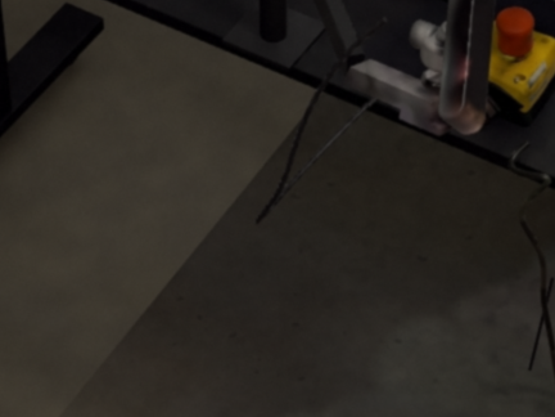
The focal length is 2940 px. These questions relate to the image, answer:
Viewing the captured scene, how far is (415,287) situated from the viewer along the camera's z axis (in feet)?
12.559

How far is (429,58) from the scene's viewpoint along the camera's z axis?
2535 mm

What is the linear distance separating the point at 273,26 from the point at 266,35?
0.051 ft

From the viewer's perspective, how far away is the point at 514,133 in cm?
286.7

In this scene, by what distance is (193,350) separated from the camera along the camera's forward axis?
375.1 cm

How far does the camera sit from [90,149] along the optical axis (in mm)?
4002

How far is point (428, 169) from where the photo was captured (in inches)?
156.64

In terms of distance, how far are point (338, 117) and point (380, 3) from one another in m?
1.053

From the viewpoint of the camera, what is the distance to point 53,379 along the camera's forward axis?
12.196ft

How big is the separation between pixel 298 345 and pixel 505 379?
0.267 m

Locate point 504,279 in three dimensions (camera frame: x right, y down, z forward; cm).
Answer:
(29.6, 9.3, 383.8)

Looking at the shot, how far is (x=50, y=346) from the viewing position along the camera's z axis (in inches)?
147.82

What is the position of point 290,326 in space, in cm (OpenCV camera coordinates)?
(1.7, 15.1, 378.1)

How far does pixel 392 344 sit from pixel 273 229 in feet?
0.829

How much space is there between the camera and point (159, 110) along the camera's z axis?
13.309ft

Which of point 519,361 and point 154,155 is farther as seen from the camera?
point 154,155

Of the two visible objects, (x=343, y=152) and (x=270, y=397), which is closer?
(x=270, y=397)

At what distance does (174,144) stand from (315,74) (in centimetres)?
109.9

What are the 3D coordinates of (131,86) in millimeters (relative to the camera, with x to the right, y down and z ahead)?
(-203, -169, 4089)

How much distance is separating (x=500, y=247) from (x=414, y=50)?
966 mm

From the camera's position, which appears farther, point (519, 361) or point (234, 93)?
point (234, 93)
